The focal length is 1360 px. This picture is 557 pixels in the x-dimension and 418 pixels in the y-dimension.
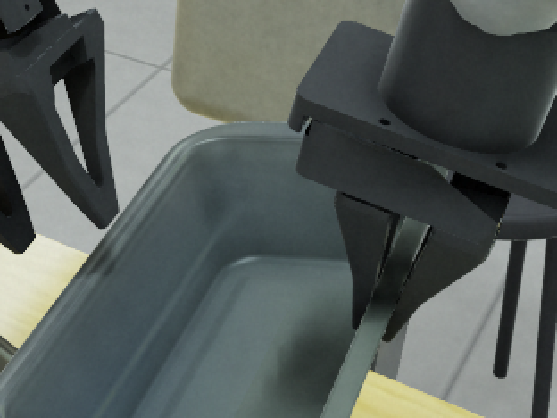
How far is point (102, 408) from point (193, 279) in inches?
3.99

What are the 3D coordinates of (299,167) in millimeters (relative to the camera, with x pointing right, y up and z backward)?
(7, 14, -461)

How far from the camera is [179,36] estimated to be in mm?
818

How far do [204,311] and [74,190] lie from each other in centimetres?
12.1

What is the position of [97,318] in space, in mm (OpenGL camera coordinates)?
(-72, -43, -535)

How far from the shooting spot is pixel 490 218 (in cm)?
45.0

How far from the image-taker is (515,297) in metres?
1.906

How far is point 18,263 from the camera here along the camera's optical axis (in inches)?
34.37

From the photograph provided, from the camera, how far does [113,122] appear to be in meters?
2.516

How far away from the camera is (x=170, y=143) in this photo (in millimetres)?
2474

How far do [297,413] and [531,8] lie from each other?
19.9cm

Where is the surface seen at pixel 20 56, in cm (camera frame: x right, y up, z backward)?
(-8.9, 5.3, -47.3)

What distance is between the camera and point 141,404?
55.1cm

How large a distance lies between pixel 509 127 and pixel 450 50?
0.033 metres

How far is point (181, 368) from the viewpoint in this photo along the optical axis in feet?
1.880

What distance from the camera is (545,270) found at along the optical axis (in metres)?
1.641
